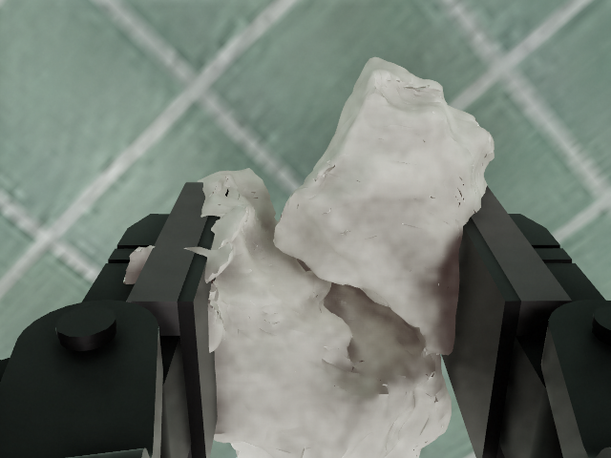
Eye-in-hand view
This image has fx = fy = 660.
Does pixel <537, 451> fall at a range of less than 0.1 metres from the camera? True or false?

true

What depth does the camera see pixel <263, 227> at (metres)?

roughly 0.092 metres

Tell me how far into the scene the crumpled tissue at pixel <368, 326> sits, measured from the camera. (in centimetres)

roughly 8.8 centimetres

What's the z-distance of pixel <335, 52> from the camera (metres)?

roughly 0.129 metres

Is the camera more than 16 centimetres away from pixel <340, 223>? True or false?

false

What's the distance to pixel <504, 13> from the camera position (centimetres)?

roughly 12.6 centimetres

